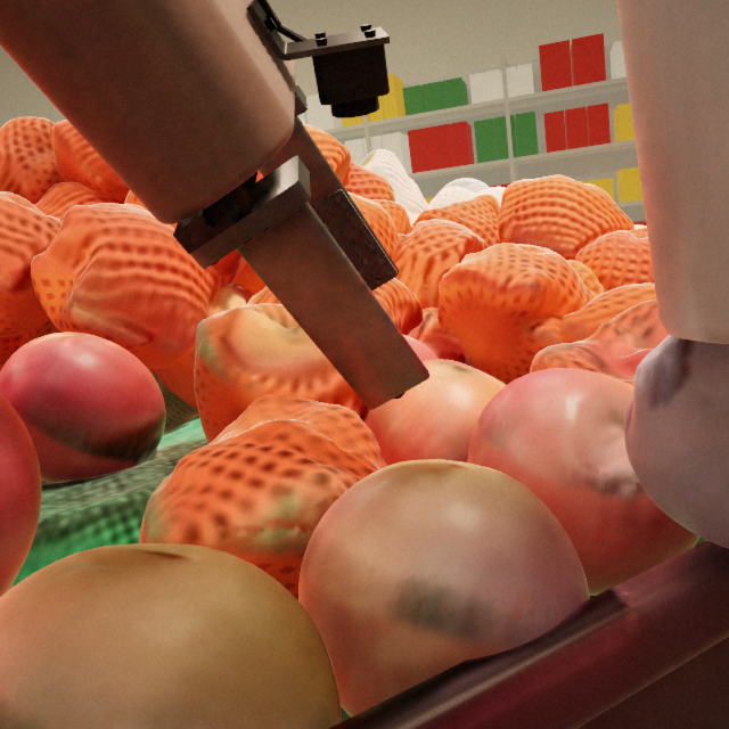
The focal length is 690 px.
Checking: how far is the spot at [283, 608] from my camera right now? (in m) A rough figure will do.
Answer: 0.15 metres
What is the depth value of the spot at [149, 579]? (in m) A rough figure will do.
Answer: 0.14 metres
Along the viewing direction, how far away is the spot at [131, 578]? (in m) A rough figure will do.
Answer: 0.14 metres
Is it more than 0.1 metres from the camera to the spot at [485, 514]? True or false?
Answer: true
please estimate depth for the spot at [222, 574]
(in m) A rough figure will do.
Answer: 0.15 metres
Give me the range from the camera to the spot at [162, 338]. (in m) A rough figure will do.
Answer: 0.39 metres
depth of the spot at [344, 166]
(in m) A rough figure will do.
Answer: 0.54 metres
Could you tell me how far apart the spot at [283, 608] and the spot at [131, 578] really are? (in m) A rough figure will do.
Answer: 0.03 metres
